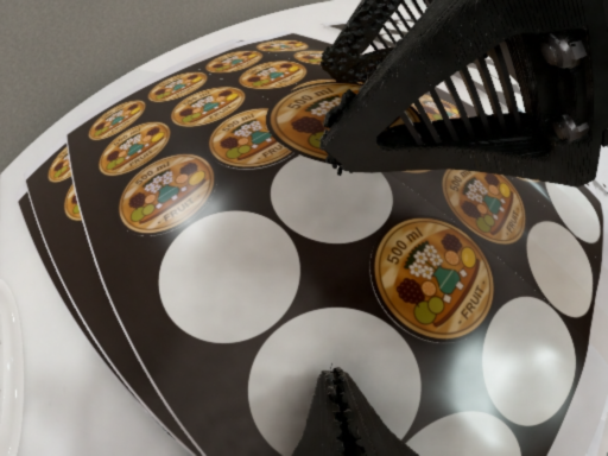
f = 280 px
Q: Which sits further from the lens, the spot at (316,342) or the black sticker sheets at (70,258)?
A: The black sticker sheets at (70,258), I'd say.
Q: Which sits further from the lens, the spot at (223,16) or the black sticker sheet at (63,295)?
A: The spot at (223,16), I'd say.
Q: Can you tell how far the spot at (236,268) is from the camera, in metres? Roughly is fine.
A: Looks like 0.11m.
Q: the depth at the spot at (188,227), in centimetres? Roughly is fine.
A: Maybe 13cm.
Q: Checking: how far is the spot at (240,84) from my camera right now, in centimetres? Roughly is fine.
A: I'd estimate 21cm.
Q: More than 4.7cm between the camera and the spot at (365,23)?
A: Yes.
